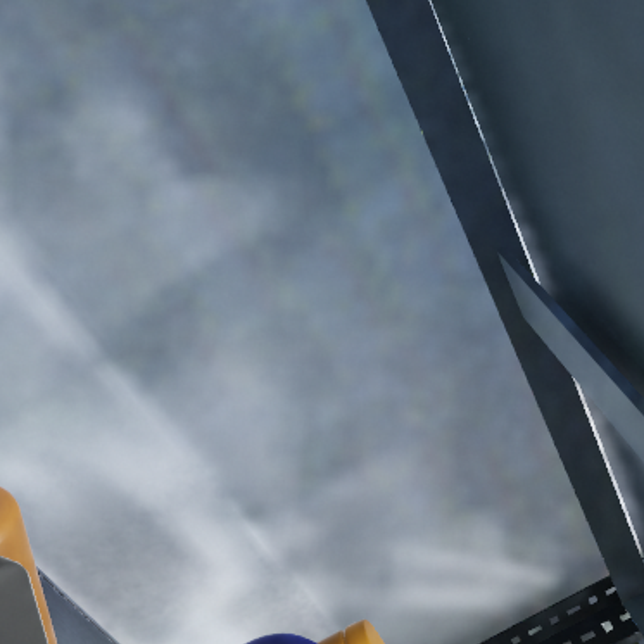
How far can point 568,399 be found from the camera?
2.116ft

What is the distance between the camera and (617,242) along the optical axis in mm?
378

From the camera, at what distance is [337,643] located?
32.5 cm

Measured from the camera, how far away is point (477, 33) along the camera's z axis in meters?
0.436

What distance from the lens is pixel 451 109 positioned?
52.7cm

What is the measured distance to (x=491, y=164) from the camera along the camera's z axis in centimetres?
54.8

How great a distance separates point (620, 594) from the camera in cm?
76.1

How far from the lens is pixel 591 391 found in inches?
19.70
